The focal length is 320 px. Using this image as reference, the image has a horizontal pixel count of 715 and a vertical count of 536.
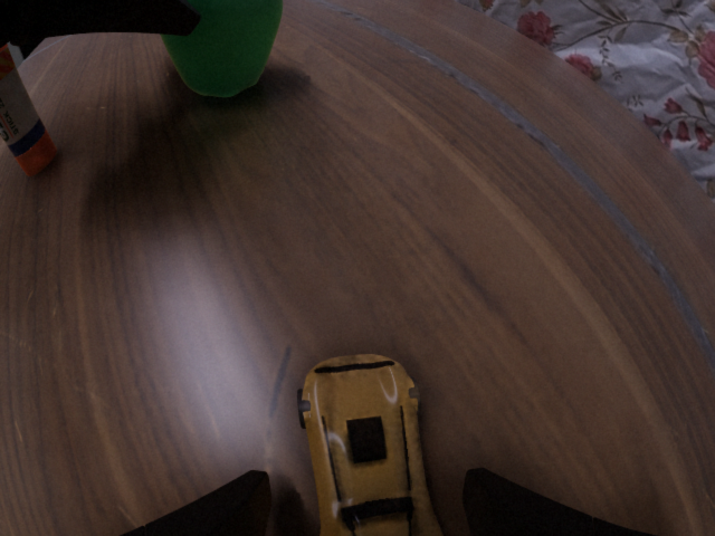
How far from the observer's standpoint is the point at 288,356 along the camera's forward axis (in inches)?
3.58

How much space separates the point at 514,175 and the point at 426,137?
0.049 m

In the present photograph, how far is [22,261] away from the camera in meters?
0.092

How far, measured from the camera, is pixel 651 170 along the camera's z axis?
0.192m

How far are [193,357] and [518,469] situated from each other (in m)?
0.106

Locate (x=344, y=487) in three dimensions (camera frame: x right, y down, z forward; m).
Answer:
(-0.003, 0.052, 0.064)

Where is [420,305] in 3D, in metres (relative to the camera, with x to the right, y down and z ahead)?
(0.021, 0.012, 0.104)

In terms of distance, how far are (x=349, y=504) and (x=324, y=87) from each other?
0.196 meters

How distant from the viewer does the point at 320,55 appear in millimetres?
197

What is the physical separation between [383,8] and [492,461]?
429 mm

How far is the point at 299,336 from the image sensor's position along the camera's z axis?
9.5 centimetres

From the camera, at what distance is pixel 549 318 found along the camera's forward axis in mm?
106

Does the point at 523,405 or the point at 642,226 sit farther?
the point at 642,226

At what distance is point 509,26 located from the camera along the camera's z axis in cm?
35.4

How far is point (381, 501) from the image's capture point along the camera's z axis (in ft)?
0.202

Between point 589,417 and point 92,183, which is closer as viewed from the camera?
point 589,417

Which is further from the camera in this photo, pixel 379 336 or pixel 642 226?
pixel 642 226
